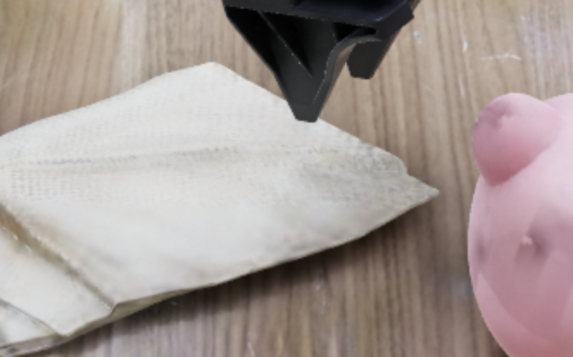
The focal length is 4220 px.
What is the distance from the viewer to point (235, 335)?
6.207ft

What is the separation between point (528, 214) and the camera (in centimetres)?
180.0

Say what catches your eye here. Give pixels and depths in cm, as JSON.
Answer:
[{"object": "folded beige cloth", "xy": [81, 190], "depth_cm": 192.3}]

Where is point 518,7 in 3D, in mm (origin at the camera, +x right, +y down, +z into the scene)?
(113, -83, 2058)

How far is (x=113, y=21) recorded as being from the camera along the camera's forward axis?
2054 millimetres

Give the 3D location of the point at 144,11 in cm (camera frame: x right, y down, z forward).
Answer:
(-6.9, -8.2, 205.9)

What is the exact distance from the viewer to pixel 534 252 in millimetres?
1793

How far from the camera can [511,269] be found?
1803 mm

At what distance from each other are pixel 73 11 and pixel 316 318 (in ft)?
0.806

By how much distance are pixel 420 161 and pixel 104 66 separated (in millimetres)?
166

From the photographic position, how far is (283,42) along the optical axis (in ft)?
6.222

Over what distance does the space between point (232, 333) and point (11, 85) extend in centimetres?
20.1

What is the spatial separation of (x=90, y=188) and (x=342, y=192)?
0.115m

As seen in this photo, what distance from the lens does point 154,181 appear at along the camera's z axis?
1.929 meters

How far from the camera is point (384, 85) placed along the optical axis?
6.617ft
